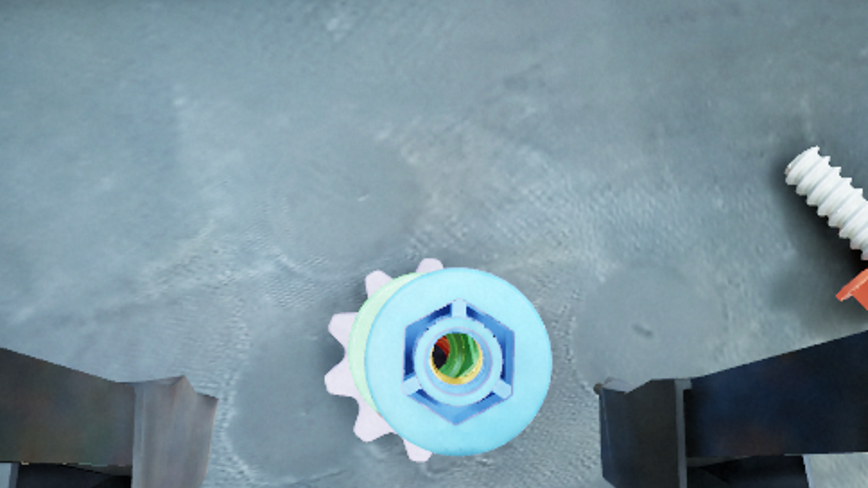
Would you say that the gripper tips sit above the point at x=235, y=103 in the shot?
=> No.
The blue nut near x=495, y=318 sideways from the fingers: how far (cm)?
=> About 1.6 cm right.
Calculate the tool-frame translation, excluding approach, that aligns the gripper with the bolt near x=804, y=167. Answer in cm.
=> Go 10.7 cm right and 4.0 cm up.
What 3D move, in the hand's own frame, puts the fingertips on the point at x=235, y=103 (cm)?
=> Using the gripper's own axes, the move from the fingertips to the point at x=235, y=103 is 4.9 cm left, 5.8 cm up and 10.1 cm forward.
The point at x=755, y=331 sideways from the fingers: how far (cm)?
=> About 9.7 cm right.
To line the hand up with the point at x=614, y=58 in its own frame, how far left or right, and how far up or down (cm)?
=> It's 5.8 cm right and 7.1 cm up in the gripper's frame.
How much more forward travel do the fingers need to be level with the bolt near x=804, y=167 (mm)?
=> 88 mm from the fingertips.
